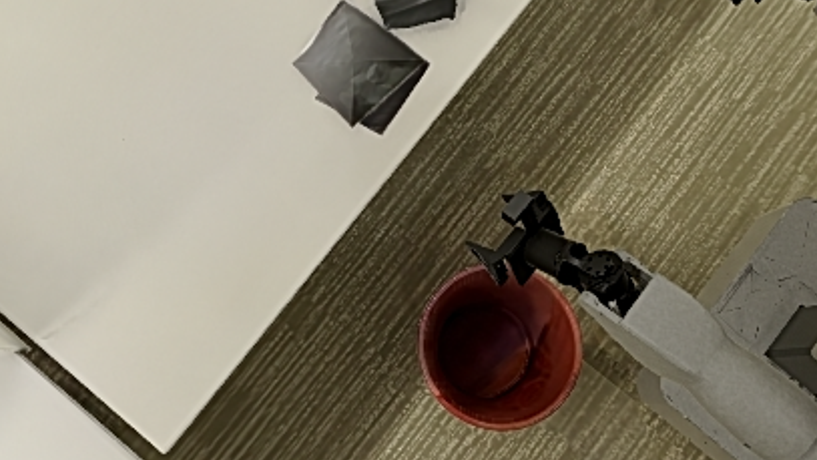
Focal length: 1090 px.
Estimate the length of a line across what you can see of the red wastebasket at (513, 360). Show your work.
Actual size ≈ 30.2 cm
Edge pixels: (440, 287), (559, 406)
Apparent size = √((559 - 440)² + (406 - 287)²) = 168 px
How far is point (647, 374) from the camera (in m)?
2.150
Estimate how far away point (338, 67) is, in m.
1.650
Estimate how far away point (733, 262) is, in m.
2.191
